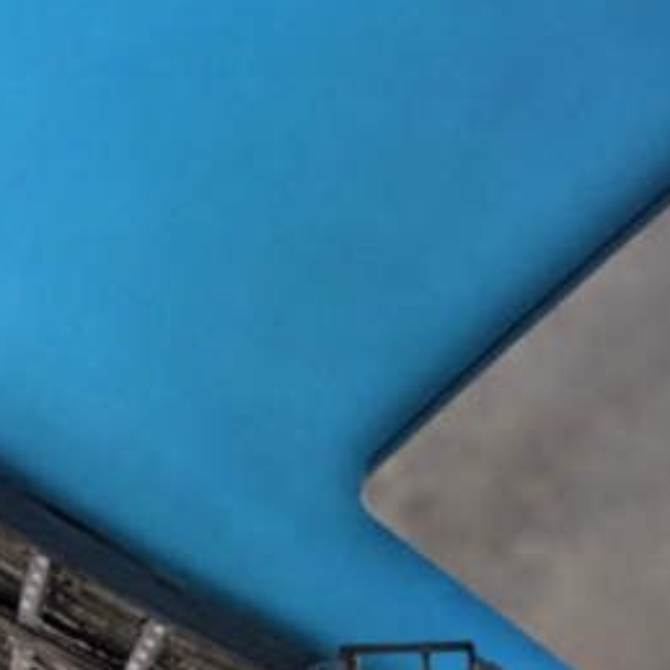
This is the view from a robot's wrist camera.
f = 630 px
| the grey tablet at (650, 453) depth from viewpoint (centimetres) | 13 |
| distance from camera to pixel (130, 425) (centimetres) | 15 |
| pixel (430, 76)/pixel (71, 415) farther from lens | pixel (71, 415) |
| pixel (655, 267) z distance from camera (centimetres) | 12 |
